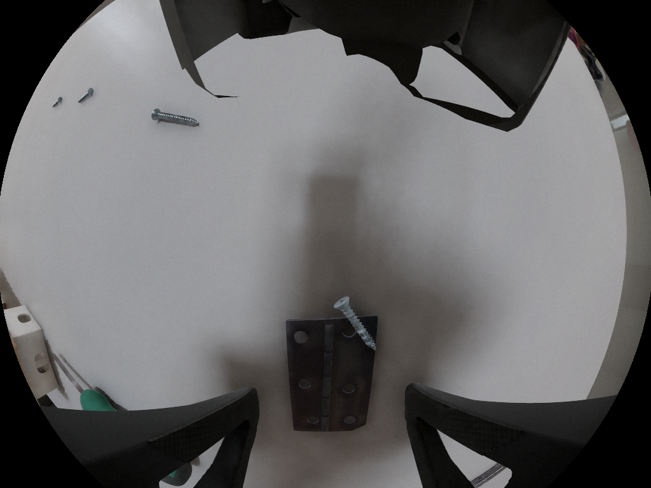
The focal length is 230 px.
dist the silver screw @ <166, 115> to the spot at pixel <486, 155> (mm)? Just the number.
159

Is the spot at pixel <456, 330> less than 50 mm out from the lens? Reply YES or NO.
NO

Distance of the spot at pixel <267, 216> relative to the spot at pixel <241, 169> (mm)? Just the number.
23

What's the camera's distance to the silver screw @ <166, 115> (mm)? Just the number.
81

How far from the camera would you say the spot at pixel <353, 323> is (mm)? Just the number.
79

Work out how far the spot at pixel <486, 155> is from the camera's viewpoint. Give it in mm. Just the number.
85

